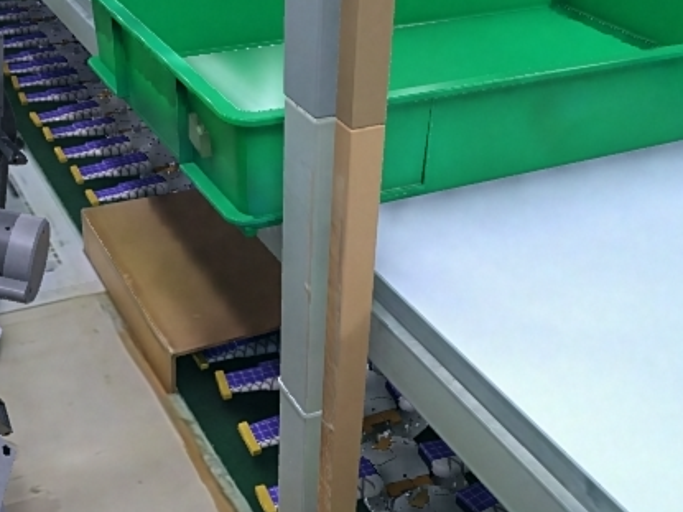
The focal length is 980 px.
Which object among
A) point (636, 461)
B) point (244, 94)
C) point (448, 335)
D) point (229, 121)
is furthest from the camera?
point (244, 94)

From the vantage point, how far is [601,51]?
3.247 ft

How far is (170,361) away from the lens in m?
1.056

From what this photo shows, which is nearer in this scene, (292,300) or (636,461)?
(636,461)

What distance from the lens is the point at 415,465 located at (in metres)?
0.977

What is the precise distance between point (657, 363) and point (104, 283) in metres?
0.866

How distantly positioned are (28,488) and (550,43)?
2.223 ft

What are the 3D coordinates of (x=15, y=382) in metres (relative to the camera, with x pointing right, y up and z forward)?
(-0.363, -0.141, 1.076)

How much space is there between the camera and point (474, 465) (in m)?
0.539

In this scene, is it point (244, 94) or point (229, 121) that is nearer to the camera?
point (229, 121)

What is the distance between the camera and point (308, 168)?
563 mm

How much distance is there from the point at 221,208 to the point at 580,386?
0.263m

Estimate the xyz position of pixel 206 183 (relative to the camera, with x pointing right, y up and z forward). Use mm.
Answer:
(-94, 50, 682)

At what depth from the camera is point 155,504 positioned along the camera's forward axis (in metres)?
0.925

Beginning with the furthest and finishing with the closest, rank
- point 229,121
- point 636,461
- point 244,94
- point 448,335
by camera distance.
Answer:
point 244,94 → point 229,121 → point 448,335 → point 636,461

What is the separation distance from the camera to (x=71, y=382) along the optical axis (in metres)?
1.081

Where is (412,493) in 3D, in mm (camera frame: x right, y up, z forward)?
(67, -226, 926)

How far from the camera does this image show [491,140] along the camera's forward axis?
0.710 m

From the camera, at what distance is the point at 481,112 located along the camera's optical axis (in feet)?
2.269

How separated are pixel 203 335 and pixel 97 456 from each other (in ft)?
0.593

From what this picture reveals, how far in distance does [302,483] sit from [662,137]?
0.396 meters

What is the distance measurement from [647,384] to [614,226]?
7.08 inches
